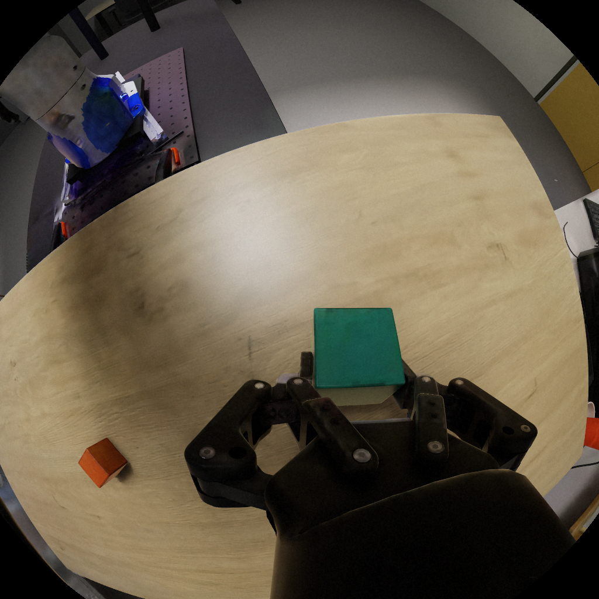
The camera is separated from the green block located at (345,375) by 12.9 centimeters.
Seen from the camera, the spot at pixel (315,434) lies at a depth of 9.5 centimeters.
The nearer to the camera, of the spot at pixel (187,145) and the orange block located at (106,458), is the orange block located at (106,458).
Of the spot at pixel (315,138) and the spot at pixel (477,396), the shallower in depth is the spot at pixel (477,396).
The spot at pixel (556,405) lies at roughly 20.7 centimeters from the camera.
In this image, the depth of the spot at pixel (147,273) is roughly 22.4 centimeters.
